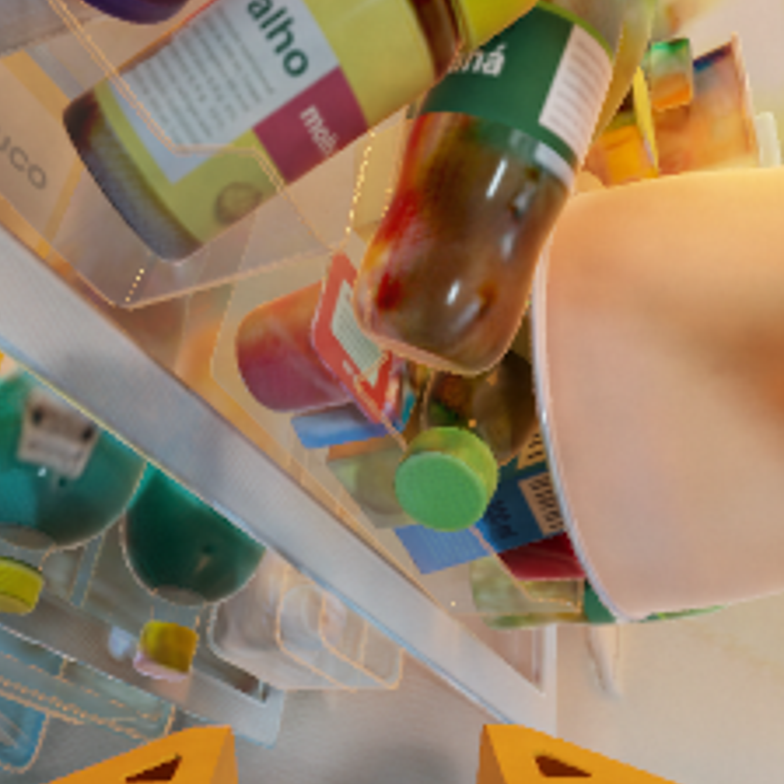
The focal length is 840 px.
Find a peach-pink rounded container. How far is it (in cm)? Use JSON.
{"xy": [768, 383], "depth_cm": 23.4}
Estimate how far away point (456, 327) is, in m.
0.235
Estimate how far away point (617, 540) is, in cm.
26.6
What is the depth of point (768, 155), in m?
0.444
